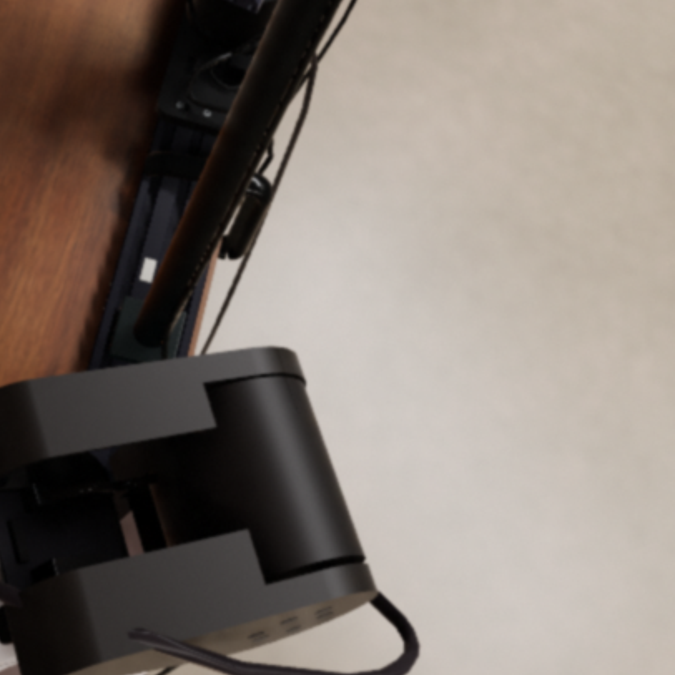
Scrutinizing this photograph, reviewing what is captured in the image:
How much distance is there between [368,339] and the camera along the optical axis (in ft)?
6.043

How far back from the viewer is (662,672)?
5.801 feet

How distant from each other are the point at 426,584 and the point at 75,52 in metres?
0.918

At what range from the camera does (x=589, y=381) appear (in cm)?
190.7

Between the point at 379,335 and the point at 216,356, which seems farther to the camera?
the point at 379,335

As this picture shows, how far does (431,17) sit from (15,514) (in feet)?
5.697

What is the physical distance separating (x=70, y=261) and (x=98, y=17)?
20.4 cm

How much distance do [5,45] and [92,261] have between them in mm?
180

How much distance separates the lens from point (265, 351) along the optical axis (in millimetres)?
489

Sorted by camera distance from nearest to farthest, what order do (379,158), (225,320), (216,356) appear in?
(216,356), (225,320), (379,158)

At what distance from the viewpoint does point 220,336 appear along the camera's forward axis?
1788 millimetres

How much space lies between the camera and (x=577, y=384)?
1.900 meters

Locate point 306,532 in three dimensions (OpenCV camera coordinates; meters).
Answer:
(-0.010, 0.063, 0.466)

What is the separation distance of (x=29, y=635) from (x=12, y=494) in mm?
50

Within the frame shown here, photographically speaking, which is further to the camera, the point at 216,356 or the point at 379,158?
the point at 379,158

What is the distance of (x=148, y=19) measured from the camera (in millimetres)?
1056

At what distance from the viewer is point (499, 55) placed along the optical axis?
209.3 cm

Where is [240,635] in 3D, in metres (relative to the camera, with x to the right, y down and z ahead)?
(-0.031, 0.096, 0.466)

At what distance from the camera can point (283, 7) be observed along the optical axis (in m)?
0.605

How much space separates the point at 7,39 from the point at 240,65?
6.83 inches

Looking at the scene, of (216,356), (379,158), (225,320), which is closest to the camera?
(216,356)

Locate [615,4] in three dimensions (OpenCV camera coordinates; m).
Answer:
(0.447, -0.535, 2.201)

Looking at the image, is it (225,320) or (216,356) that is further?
(225,320)
